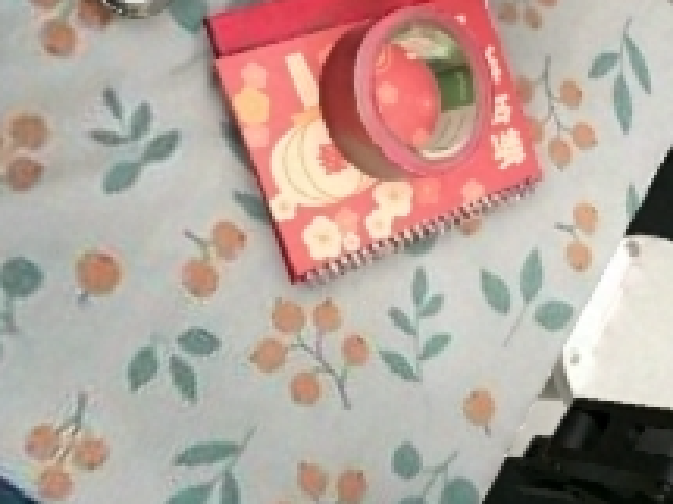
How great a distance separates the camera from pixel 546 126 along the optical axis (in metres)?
0.879

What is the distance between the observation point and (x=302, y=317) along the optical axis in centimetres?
77.5

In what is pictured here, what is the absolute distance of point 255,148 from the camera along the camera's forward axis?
0.753 m

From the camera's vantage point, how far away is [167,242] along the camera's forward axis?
2.417 feet

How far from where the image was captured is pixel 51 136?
2.326 ft

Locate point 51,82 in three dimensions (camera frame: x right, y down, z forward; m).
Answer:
(-0.163, -0.097, 0.711)

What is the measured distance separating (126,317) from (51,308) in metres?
0.044

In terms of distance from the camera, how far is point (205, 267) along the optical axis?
74.7 cm

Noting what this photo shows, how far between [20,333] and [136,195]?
0.103m

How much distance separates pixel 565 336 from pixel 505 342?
2.05 inches

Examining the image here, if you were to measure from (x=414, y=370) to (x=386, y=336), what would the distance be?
31 mm

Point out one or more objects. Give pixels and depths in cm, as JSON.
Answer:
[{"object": "red tape roll", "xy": [370, 139], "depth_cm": 74.3}, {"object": "red calendar", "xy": [273, 86], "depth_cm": 76.1}]

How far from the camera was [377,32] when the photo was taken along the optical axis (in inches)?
29.42

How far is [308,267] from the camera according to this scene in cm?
76.8

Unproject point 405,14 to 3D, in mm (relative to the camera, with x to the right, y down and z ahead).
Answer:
(43, -147, 758)
